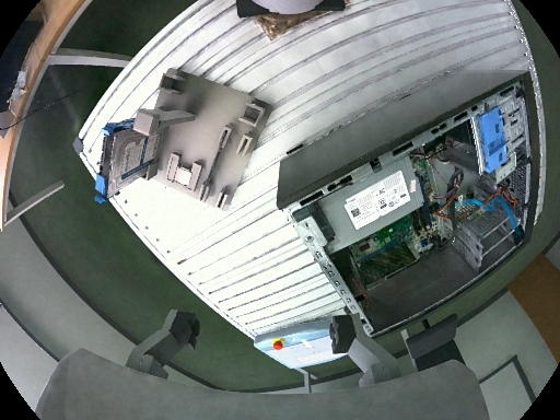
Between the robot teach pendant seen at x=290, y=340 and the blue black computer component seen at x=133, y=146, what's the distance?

0.622 m.

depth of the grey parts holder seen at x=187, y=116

0.305 m.

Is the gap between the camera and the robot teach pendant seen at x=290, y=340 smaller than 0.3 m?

No.

